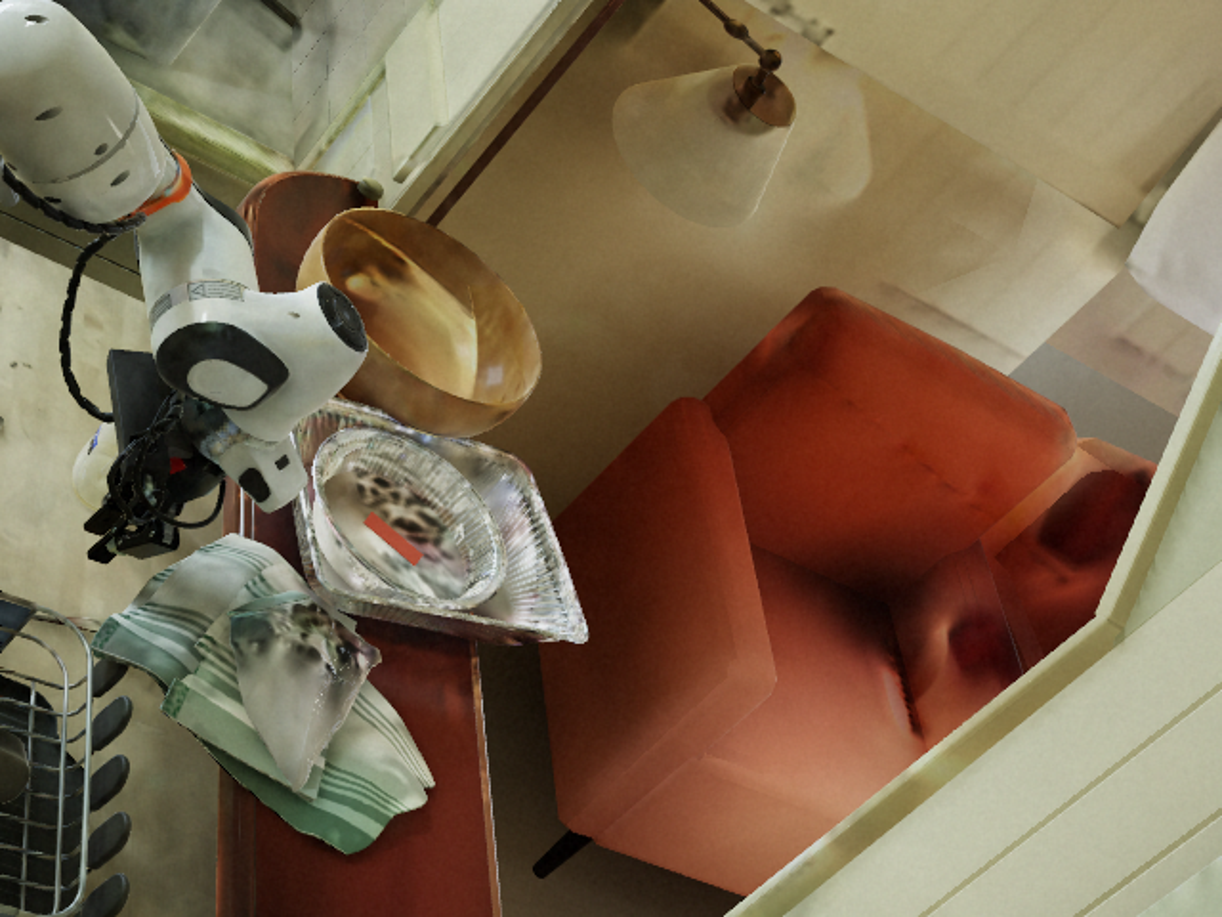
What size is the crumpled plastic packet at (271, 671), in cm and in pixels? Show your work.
Physical size ≈ 12.7 cm
Opposite edges: (229, 639), (341, 724)
Apparent size = √((341 - 229)² + (724 - 639)²) = 141 px
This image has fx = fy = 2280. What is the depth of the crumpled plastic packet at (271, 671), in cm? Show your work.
Depth = focal length · physical size / apparent size = 2280 · 12.7 / 141 = 205.4 cm
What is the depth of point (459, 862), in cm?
205.2
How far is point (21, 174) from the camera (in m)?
1.675
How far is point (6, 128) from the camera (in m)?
1.630
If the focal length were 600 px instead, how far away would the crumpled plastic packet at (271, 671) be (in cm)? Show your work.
Depth = focal length · physical size / apparent size = 600 · 12.7 / 141 = 54.0 cm
